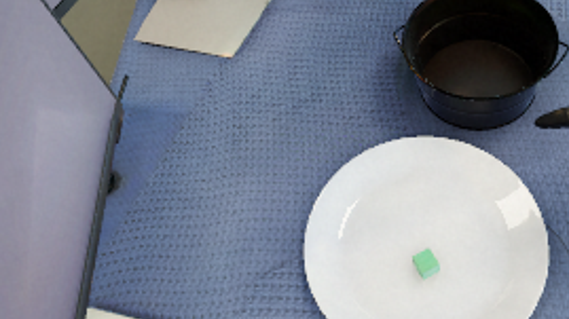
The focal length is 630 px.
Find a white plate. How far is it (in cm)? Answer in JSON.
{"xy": [398, 311], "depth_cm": 61.6}
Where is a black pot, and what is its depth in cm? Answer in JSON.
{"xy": [453, 64], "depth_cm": 78.5}
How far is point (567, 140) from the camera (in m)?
0.702
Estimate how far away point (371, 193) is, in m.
0.697
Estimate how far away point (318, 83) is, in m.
0.802
